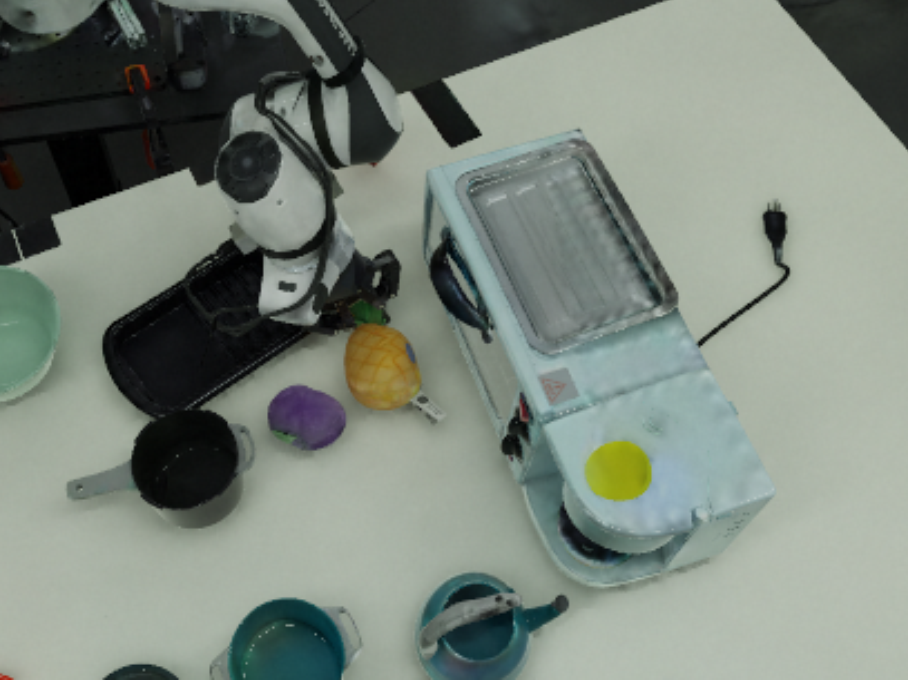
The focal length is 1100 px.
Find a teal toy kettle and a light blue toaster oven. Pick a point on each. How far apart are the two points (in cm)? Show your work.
Teal toy kettle: at (469, 647), depth ≈ 114.1 cm
Light blue toaster oven: at (636, 426), depth ≈ 104.1 cm
Difference in the image plane ≈ 28.4 cm
Depth difference = 114.1 − 104.1 = 10.0 cm
Distance = √(difference in the image plane² + depth difference²) = √(28.4² + 10.0²) = 30.1 cm
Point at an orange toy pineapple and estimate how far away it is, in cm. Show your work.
Location: (371, 382)
Edge pixels: (348, 387), (414, 354)
Span in the image = √((414 − 348)² + (387 − 354)²) = 74 px
Physical span ≈ 8.4 cm
Distance from the camera = focal length × physical span ÷ span in the image = 1100 × 8.4 ÷ 74 = 124.9 cm
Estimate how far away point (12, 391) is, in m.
1.212
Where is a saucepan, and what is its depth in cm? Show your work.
Location: (201, 449)
Edge pixels: (152, 505), (176, 410)
Span in the image = √((176 − 152)² + (505 − 410)²) = 98 px
Physical span ≈ 11.2 cm
Distance from the camera = focal length × physical span ÷ span in the image = 1100 × 11.2 ÷ 98 = 125.7 cm
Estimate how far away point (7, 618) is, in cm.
116.2
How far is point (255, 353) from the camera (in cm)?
131.4
